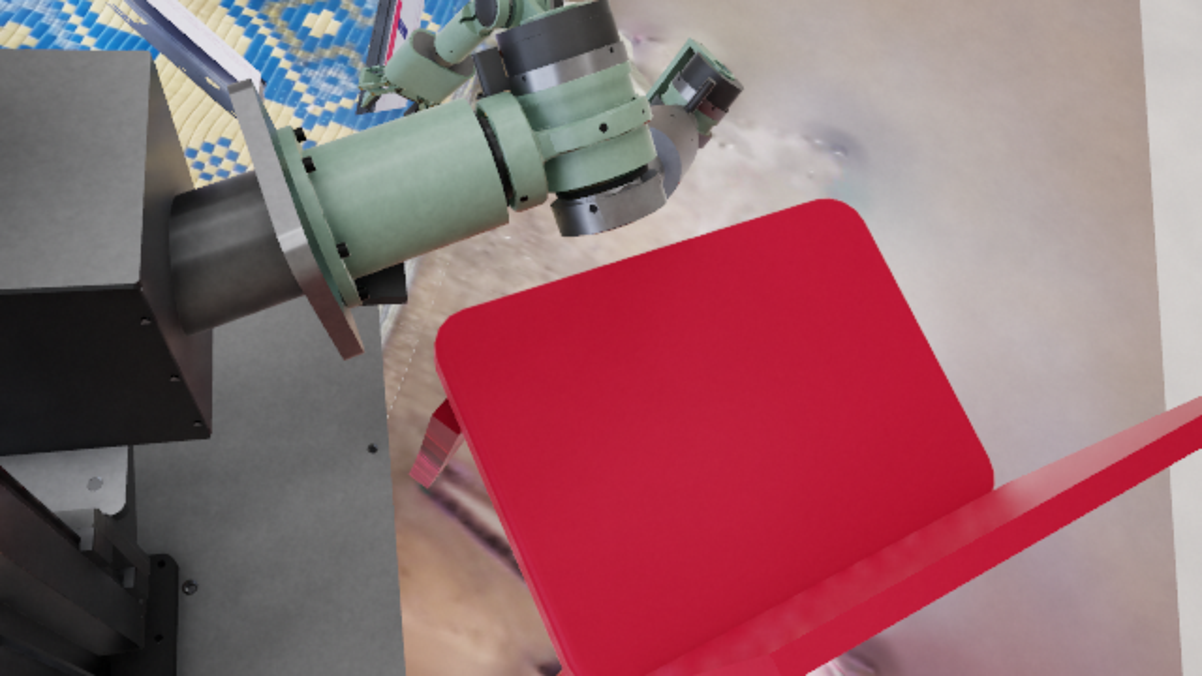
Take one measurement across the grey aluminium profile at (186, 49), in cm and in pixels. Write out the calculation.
True span ≈ 8.2 cm
Opposite edges: (174, 64), (207, 26)
Span in pixels = √((207 − 174)² + (64 − 26)²) = 50 px
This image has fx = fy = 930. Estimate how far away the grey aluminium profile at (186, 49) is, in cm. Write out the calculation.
Depth = focal length × true span / span in pixels = 930 × 8.2 / 50 = 152.5 cm
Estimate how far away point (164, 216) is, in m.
0.570
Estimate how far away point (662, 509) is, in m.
0.809
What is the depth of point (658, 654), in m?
0.753
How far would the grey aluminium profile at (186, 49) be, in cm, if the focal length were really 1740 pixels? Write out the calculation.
Depth = focal length × true span / span in pixels = 1740 × 8.2 / 50 = 285.4 cm
